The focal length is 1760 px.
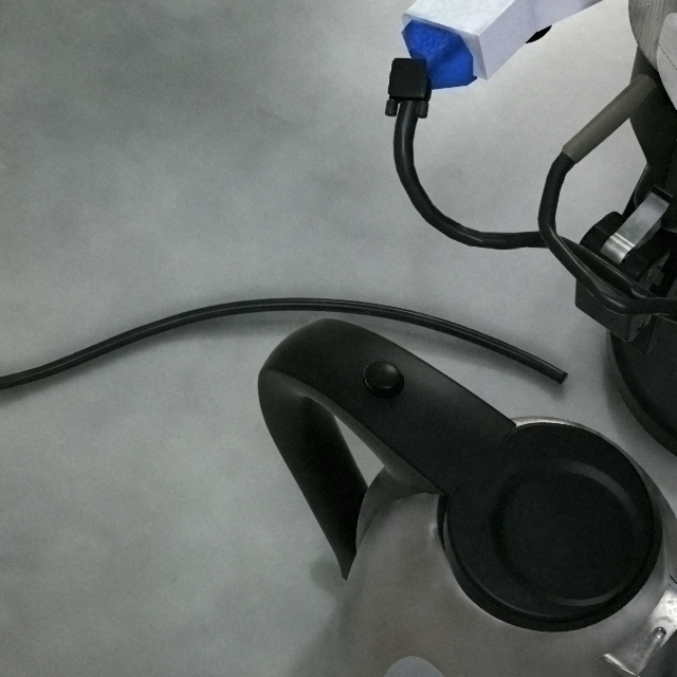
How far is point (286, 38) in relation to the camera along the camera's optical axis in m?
1.02

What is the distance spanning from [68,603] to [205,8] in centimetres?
37.3

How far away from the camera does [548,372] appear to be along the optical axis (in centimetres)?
90.2

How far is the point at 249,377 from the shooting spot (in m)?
0.91

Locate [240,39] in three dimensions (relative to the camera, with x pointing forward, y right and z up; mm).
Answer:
(1021, -57, 174)

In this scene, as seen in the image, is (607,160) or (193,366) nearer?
(193,366)

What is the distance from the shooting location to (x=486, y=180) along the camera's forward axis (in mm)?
970

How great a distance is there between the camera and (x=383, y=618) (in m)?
0.70

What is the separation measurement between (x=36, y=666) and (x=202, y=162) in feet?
0.98

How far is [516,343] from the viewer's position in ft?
3.02

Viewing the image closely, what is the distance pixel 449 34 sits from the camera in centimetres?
60.8

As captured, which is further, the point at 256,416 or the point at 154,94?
the point at 154,94

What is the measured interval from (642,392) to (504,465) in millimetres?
235

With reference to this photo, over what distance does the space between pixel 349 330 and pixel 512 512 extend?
0.340 feet

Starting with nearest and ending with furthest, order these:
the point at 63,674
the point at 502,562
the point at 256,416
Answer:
1. the point at 502,562
2. the point at 63,674
3. the point at 256,416

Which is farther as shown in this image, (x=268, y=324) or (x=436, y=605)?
(x=268, y=324)

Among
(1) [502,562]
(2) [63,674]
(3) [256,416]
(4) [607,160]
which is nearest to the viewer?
(1) [502,562]

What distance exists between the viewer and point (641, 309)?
0.56m

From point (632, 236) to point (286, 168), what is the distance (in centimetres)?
35.6

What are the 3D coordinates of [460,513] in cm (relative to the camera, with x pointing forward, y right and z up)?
(65.5, 4.6, -6.5)

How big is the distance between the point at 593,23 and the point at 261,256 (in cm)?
24.7

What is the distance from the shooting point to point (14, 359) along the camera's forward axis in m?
0.92

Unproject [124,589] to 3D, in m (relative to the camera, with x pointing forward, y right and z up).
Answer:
(0.855, -0.104, -0.122)
